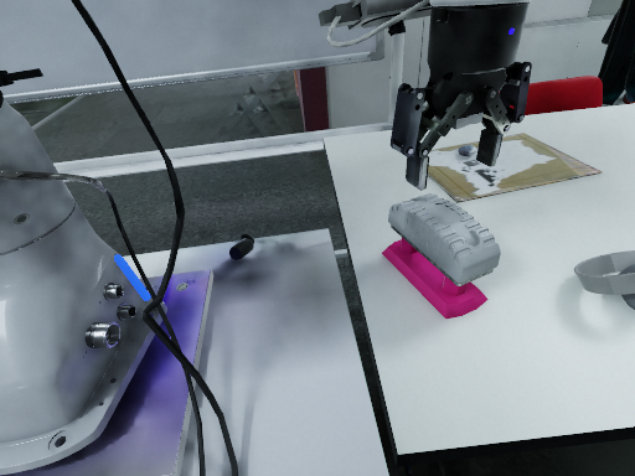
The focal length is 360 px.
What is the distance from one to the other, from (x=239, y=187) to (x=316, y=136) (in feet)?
4.282

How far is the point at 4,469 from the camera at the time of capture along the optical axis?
0.283 meters

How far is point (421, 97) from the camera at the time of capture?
1.015 feet

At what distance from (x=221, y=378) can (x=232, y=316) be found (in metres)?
0.083

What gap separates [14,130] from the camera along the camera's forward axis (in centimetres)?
27.2

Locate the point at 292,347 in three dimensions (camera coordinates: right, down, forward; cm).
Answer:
(-2.8, 12.1, 39.6)

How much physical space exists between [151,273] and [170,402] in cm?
22.7

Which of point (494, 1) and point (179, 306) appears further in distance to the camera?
point (179, 306)

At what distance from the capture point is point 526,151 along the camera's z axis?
0.750 meters

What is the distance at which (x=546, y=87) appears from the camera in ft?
3.522

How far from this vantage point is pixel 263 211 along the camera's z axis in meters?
2.023

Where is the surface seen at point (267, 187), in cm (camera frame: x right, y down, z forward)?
(-31.4, -31.4, 223.7)

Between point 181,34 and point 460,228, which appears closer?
point 460,228

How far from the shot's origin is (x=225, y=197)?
7.161ft

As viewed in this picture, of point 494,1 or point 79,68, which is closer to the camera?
point 494,1

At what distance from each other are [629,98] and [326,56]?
1.259 meters

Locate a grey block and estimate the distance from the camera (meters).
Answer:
[435,233], 0.405 meters

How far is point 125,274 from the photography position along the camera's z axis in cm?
37.9
